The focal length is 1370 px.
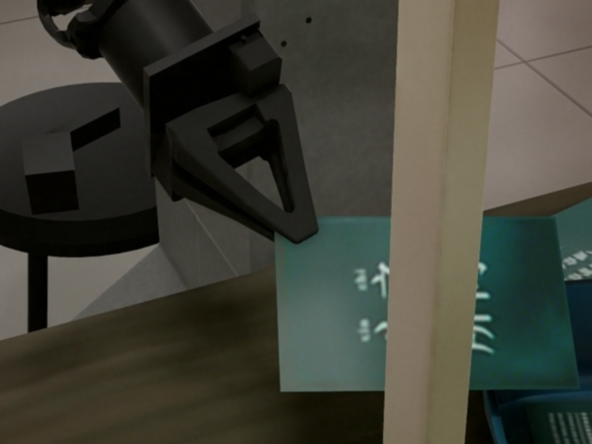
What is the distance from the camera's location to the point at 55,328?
0.833 metres

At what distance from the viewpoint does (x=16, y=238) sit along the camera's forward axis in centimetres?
143.4

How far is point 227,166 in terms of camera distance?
686mm

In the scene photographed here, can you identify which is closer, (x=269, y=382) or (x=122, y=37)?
(x=122, y=37)

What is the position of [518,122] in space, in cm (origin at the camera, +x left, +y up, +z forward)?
(-40.5, 18.2, 249.3)

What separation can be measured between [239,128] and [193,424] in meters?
0.175

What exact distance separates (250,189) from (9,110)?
988 millimetres

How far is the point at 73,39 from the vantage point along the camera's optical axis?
0.737 meters

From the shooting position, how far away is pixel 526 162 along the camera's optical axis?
2.379m

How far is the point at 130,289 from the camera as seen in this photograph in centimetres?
135.9

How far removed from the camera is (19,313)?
2.040 metres

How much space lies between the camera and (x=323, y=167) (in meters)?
0.920

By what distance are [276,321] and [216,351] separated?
1.79 inches

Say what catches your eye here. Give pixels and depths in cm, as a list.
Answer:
- wooden clothesline stand [434,102]: 31.6 cm

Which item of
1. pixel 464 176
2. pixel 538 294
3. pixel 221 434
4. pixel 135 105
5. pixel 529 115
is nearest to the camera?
pixel 464 176

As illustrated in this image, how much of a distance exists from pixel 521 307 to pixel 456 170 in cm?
37.1

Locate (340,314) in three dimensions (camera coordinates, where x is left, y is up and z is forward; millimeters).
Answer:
(-22, -45, 670)

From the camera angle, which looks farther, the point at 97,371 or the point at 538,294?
the point at 97,371
